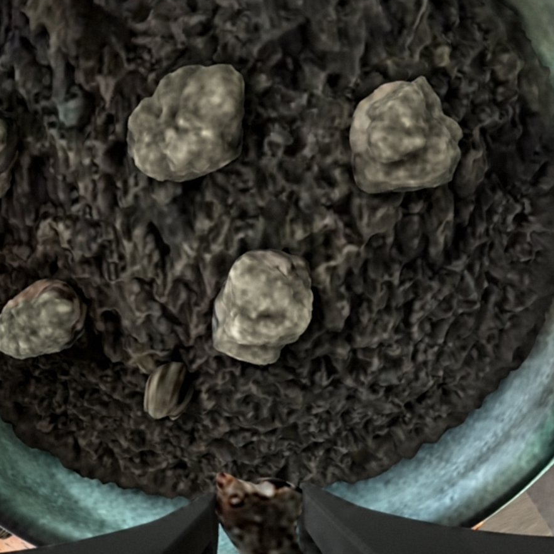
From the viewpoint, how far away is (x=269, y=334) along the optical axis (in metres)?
0.091

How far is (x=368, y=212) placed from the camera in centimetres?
10.2

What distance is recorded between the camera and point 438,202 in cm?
10.3

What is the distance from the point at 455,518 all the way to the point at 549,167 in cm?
11.1

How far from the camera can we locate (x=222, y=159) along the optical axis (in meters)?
0.084

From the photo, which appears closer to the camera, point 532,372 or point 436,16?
point 436,16

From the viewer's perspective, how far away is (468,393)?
120 mm

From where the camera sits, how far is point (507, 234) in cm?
10.9

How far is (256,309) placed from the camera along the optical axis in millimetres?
91

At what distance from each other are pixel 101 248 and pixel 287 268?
2.23 inches

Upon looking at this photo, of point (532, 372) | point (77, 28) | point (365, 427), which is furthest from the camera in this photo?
point (365, 427)

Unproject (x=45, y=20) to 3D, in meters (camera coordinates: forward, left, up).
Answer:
(0.077, 0.070, 0.076)

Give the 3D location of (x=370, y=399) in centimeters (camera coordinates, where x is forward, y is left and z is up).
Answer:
(12.5, -3.3, -4.4)

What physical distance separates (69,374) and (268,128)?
108 millimetres

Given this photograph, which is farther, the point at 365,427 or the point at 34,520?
the point at 365,427

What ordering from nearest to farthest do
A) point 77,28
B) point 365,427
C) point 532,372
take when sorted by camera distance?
point 77,28, point 532,372, point 365,427

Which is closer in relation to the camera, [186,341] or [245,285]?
[245,285]

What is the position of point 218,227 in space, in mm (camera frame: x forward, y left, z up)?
(103, 16, 14)

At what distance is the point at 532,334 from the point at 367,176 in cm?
8.7

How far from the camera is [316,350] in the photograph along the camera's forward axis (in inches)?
4.61

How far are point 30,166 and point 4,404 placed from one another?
94 mm

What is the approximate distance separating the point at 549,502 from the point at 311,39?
0.389 meters

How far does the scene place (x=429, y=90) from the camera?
0.261ft
